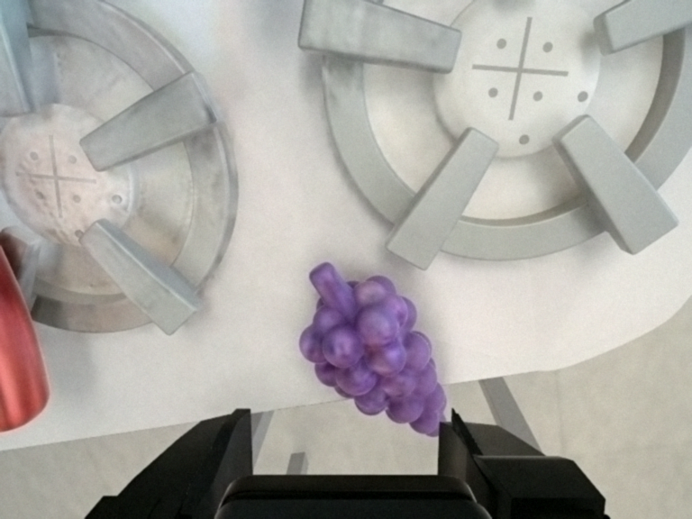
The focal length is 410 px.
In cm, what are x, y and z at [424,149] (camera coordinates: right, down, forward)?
(2.9, -4.1, 15.4)

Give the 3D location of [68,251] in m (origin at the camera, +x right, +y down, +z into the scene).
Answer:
(-0.117, -0.003, 0.174)

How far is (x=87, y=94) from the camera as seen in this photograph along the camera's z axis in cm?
15.5

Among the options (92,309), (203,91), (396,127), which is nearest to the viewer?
(203,91)

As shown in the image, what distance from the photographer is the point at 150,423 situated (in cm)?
20.1

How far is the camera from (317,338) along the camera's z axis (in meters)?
0.143

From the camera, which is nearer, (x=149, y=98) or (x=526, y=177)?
(x=149, y=98)

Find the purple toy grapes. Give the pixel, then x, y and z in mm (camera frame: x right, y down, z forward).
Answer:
[348,339], at (1, 26, 135)

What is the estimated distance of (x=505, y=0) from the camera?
130 millimetres

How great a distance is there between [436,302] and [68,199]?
0.491 ft

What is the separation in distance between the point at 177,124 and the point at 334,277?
0.236 feet

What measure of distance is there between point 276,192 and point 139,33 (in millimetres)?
70

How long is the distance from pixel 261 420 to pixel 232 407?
1.560ft

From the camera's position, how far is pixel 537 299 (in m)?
0.170

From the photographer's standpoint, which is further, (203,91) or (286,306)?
(286,306)

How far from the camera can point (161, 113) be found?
13.4cm

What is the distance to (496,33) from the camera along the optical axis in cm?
13.2

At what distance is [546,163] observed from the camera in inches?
5.99
